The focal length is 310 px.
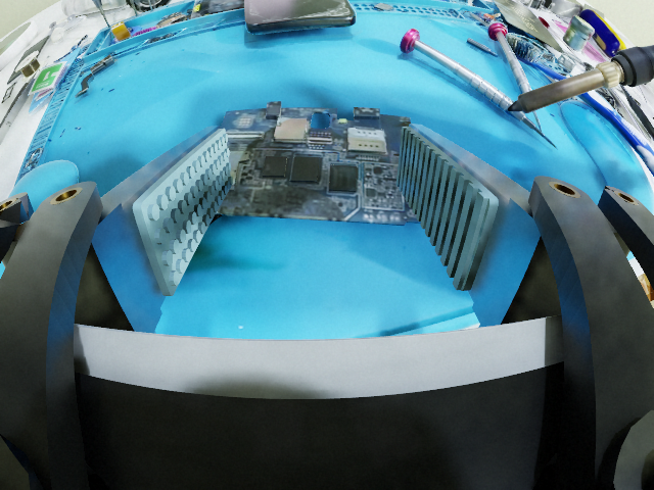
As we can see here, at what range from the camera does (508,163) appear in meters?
0.14

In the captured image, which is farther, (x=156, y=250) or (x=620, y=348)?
(x=156, y=250)

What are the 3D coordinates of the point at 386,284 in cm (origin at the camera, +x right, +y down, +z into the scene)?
(2.2, 1.5, 11.3)

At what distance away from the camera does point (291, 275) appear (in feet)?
0.37

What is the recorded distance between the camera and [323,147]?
0.13 m

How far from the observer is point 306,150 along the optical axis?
0.13 m

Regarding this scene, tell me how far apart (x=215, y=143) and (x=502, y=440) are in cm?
9.3

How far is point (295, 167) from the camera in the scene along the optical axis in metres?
0.13

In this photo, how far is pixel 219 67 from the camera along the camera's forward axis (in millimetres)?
161

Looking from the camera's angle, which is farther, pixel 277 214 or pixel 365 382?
pixel 277 214

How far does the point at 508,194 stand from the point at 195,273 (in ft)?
0.35

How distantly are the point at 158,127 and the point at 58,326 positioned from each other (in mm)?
159

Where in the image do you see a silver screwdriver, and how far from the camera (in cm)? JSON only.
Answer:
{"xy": [407, 40], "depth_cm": 15.6}

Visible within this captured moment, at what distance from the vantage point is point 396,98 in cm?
15.3

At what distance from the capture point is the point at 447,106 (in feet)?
0.50

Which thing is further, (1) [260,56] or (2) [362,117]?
(1) [260,56]

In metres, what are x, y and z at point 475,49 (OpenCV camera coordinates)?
(0.115, -0.152, 0.186)

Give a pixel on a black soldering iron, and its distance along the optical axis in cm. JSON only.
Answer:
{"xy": [607, 75], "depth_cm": 7.3}

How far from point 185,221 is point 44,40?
451 mm
